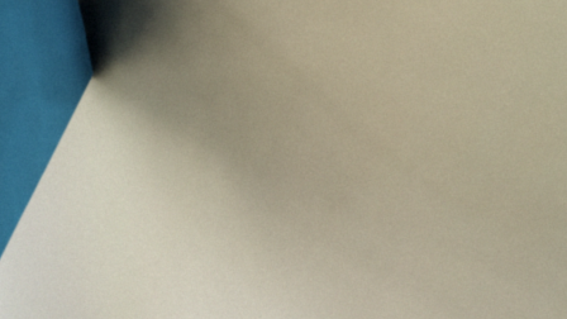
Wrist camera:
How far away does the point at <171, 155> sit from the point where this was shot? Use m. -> 0.082 metres
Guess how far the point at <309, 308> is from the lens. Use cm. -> 7.6 centimetres
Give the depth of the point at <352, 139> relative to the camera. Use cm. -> 6.2 centimetres
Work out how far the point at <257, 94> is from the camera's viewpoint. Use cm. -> 6.8 centimetres
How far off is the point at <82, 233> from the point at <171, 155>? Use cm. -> 3.0 centimetres
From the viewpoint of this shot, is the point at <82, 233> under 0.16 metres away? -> yes
